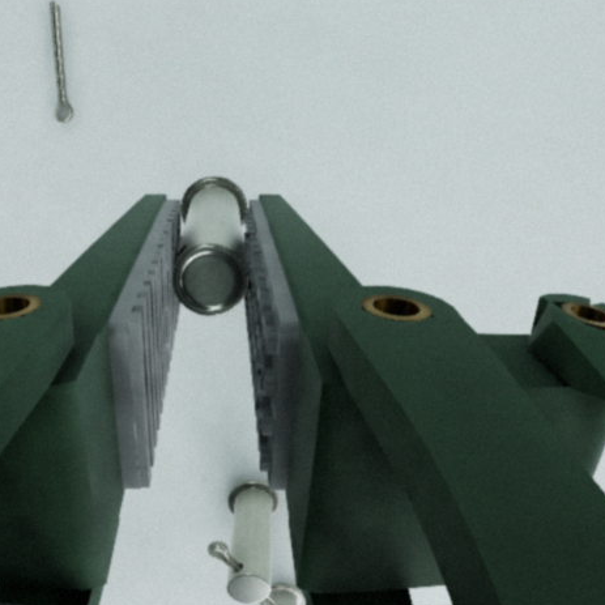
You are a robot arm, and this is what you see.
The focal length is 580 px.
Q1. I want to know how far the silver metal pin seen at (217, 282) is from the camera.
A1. The depth is 100 mm.

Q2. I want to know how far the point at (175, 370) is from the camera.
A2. The depth is 263 mm.

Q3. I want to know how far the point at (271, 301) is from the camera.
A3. The depth is 68 mm.

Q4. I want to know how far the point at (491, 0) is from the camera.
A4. The depth is 216 mm.

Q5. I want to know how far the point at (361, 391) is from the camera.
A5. The depth is 40 mm.

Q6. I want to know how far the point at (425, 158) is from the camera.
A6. The depth is 237 mm.

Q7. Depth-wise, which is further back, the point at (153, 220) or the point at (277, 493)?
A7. My answer is the point at (277, 493).

